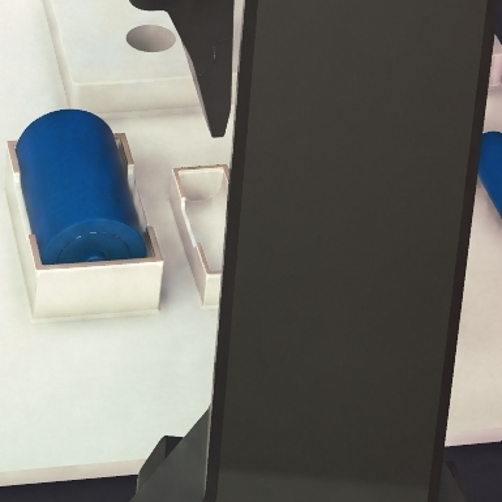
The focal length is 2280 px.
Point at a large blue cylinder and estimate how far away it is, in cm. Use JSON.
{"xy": [90, 210], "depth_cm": 68.1}
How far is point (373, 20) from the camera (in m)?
0.35
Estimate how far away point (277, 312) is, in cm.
37.1
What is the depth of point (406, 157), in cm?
35.9
